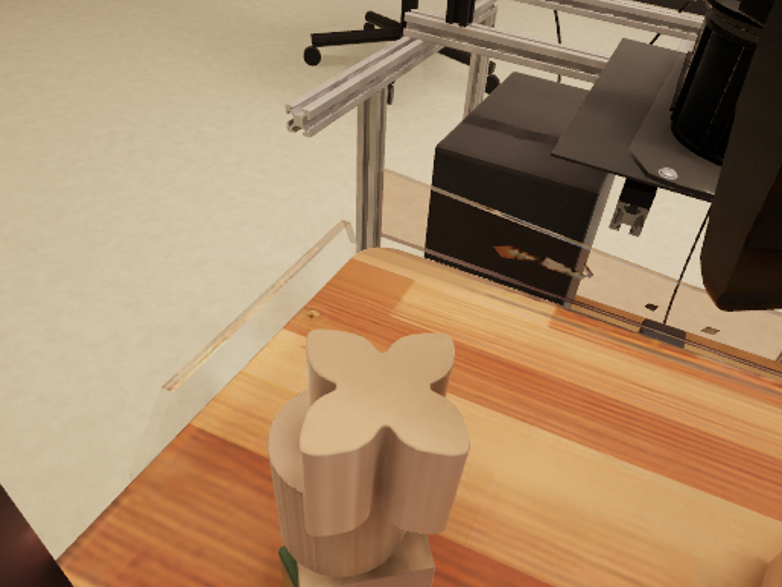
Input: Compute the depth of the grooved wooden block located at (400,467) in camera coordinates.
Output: 89mm
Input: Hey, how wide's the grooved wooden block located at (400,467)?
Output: 24mm
